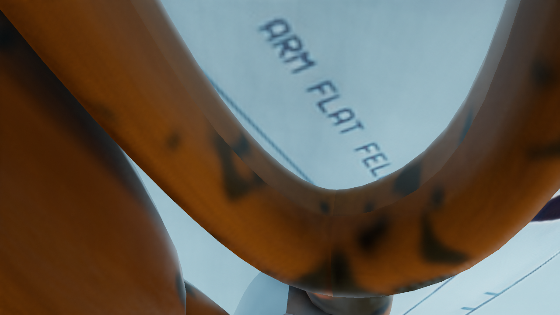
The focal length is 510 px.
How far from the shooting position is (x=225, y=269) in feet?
0.491

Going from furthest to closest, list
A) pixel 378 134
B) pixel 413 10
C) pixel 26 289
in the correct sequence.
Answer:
pixel 378 134, pixel 413 10, pixel 26 289

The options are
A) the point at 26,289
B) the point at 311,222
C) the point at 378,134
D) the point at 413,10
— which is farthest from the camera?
the point at 378,134

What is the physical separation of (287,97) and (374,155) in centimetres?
2.6

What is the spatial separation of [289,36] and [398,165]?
43 mm

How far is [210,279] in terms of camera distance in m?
0.155

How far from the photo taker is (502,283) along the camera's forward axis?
0.163 m

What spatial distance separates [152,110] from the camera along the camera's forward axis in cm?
3.8

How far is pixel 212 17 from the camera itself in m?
0.082

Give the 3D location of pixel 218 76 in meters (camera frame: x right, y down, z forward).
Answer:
(-0.011, -0.014, 0.092)

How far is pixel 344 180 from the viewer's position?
0.118m

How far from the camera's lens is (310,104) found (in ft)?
0.322

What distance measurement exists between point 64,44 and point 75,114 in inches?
0.47

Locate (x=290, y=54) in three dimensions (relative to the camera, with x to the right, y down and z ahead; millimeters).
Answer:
(2, -18, 89)

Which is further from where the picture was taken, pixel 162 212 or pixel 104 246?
pixel 162 212

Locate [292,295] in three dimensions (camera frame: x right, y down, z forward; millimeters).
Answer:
(2, 18, 68)

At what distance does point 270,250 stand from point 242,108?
5.1 centimetres

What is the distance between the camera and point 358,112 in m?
0.100

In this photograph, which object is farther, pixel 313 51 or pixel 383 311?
pixel 313 51

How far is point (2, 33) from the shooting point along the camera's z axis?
0.121ft

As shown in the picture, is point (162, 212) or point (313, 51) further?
point (162, 212)
